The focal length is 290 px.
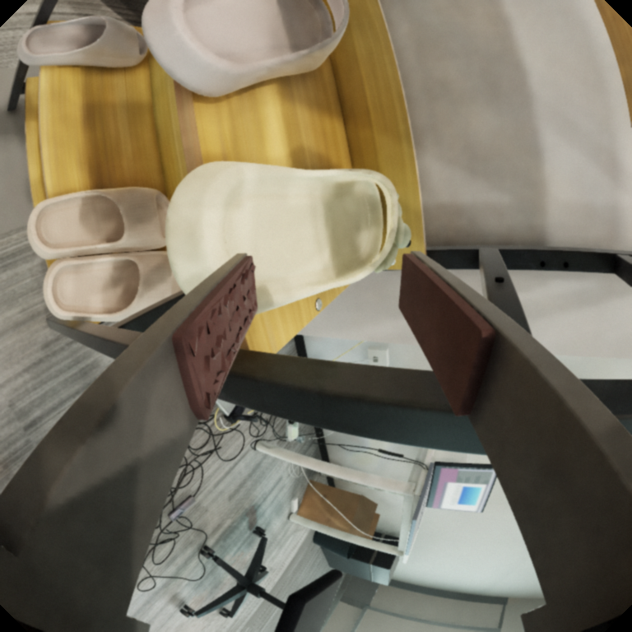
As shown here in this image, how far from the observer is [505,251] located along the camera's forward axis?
29.3 cm

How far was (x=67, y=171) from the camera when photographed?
1.010 feet

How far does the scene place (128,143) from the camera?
1.290ft

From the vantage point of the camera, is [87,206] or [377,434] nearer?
[377,434]

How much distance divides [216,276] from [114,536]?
0.197 ft

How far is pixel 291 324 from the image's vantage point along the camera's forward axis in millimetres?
226

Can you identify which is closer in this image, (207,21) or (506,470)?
(506,470)

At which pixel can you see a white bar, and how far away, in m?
(419, 479), 0.896 m

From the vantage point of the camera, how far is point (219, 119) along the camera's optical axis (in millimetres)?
143

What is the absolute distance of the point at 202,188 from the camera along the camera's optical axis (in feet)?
0.379

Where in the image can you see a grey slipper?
(128, 45)

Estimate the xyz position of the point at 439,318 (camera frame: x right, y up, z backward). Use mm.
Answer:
(27, -1, -62)

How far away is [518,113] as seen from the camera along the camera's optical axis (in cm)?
23.7

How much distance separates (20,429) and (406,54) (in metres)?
1.049

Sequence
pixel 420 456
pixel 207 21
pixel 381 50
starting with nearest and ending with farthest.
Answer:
1. pixel 207 21
2. pixel 381 50
3. pixel 420 456

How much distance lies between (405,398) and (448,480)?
110.8 centimetres

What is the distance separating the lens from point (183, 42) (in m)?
0.086

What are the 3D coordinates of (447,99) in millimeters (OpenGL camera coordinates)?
(164, 271, -273)

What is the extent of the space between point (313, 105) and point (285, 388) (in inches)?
10.28

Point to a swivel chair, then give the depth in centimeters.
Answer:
(309, 606), 71.2 centimeters
